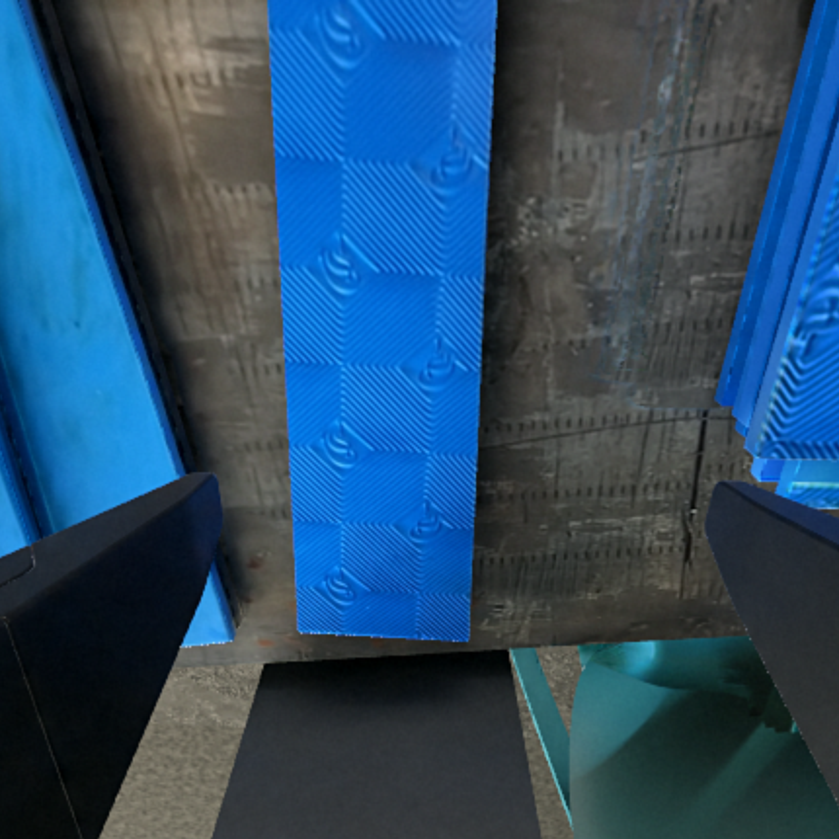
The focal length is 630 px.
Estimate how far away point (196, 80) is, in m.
0.215
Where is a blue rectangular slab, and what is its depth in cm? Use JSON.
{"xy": [30, 278], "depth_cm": 22.9}
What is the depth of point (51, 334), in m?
0.238
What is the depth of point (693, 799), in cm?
59.9
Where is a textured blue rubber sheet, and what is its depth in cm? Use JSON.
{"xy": [414, 131], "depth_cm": 19.9}
